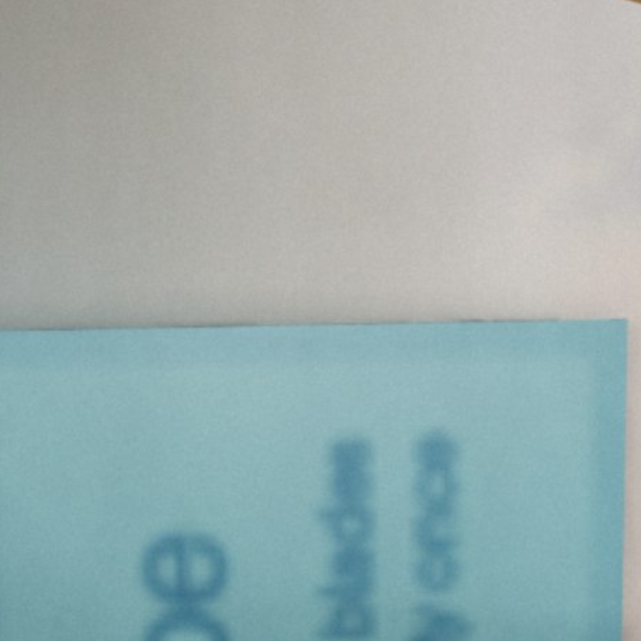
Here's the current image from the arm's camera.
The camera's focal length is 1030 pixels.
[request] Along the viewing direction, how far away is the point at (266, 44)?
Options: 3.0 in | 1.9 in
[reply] 3.0 in
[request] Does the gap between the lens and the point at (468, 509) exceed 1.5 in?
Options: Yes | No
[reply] Yes
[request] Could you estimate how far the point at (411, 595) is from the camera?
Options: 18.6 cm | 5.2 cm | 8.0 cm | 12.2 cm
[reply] 8.0 cm
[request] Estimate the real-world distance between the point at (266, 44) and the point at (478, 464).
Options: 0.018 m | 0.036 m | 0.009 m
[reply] 0.036 m
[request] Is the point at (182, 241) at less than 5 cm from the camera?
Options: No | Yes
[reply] No
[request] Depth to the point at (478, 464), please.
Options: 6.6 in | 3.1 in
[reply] 3.1 in
